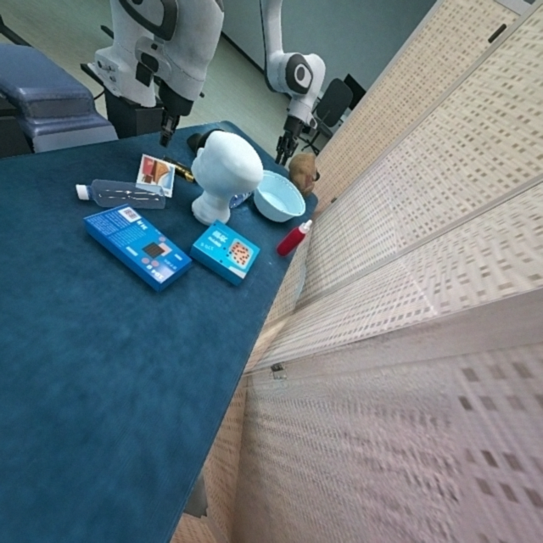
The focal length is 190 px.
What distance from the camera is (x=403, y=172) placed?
71.1 cm

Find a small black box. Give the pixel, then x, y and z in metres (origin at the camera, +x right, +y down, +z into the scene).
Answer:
[187, 175], at (-0.298, -0.343, 0.665)

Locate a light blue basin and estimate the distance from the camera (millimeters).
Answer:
[276, 193], 912 millimeters

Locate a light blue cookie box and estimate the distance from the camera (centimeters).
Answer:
(236, 254), 56.0 centimeters

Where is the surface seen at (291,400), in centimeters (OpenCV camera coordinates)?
(3.9, 25.4, 36.6)

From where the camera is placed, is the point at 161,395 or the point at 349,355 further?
the point at 161,395

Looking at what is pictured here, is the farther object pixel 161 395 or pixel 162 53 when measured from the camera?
pixel 162 53

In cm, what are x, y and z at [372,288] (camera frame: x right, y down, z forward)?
(25.8, 4.2, 47.8)

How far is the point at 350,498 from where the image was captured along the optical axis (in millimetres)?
270

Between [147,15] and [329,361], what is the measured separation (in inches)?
26.39

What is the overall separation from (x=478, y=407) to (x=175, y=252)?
0.55 meters

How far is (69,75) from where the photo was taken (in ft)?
1.97

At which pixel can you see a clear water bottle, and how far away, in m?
(97,192), 0.441 m

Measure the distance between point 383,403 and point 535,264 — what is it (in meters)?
0.22

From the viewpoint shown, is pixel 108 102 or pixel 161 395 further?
pixel 108 102

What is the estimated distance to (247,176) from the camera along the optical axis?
0.48 m

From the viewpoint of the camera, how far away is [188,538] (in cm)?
60.2

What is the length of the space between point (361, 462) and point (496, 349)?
230mm

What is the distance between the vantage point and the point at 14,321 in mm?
314

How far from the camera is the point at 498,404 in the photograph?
0.529ft

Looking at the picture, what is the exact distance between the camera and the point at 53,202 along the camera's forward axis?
429 millimetres
